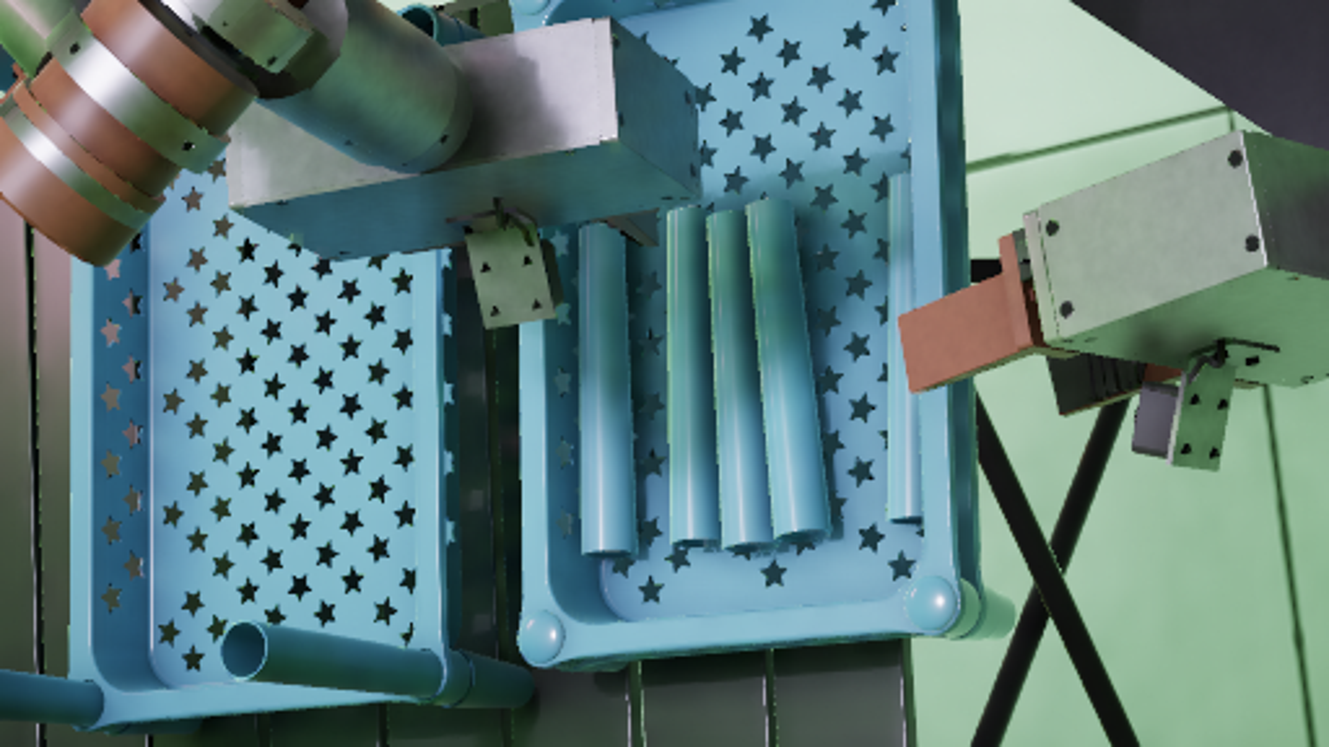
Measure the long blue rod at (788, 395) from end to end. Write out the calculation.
True span ≈ 13.1 cm
Edge pixels: (769, 199), (803, 541)
Span in the image = √((803 - 769)² + (541 - 199)²) = 344 px
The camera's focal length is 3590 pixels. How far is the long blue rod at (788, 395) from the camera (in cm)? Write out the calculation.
Distance from the camera = focal length · true span / span in the image = 3590 · 13.1 / 344 = 136.7 cm
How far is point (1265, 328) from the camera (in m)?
1.12
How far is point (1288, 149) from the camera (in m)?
1.08
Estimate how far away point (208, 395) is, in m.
1.50
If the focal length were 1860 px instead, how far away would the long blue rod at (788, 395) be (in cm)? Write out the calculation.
Distance from the camera = focal length · true span / span in the image = 1860 · 13.1 / 344 = 70.8 cm
